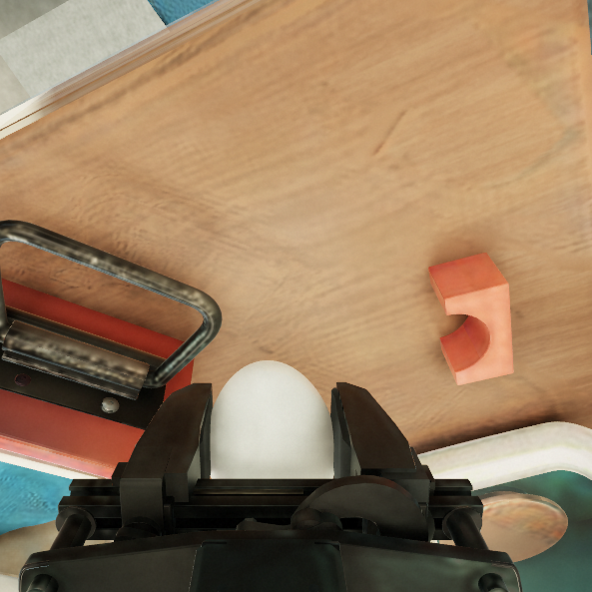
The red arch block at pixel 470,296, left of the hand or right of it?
The red arch block at pixel 470,296? right.
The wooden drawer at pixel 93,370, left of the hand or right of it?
The wooden drawer at pixel 93,370? left.
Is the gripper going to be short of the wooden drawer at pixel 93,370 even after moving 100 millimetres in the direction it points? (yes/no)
No
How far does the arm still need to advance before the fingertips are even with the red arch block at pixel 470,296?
The red arch block at pixel 470,296: 70 millimetres.
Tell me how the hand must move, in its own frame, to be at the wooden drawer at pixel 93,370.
You'd move 79 millimetres left, 13 millimetres down and 56 millimetres forward.
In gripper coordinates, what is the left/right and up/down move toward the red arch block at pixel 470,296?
It's 91 millimetres right and 17 millimetres up.
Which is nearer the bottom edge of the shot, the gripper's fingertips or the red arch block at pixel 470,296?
The gripper's fingertips are closer to the bottom edge than the red arch block at pixel 470,296.
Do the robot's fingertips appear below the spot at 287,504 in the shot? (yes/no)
No.
